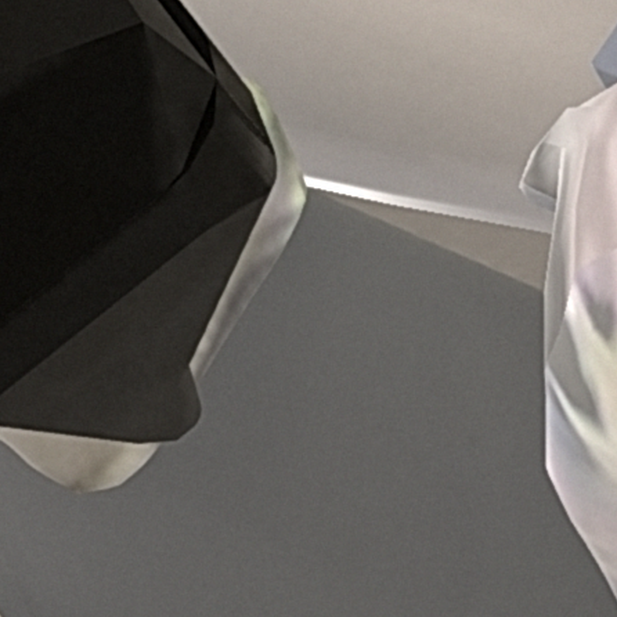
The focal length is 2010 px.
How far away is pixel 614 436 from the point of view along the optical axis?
23.5 cm

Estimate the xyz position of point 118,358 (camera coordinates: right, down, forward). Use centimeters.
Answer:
(-1.0, 0.3, 11.0)

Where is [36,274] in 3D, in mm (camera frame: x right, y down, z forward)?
(-12, -2, 90)

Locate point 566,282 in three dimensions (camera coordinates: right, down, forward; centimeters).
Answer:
(3.3, -0.3, 25.7)

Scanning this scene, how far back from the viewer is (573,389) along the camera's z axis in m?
0.248

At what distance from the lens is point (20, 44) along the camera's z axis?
83 mm

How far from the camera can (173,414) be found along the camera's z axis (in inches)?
5.90

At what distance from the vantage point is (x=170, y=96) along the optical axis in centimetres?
8.7

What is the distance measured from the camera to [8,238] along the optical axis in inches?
3.48

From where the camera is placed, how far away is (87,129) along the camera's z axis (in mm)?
86

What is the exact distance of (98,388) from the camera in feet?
0.375

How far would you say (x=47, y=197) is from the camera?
88 mm
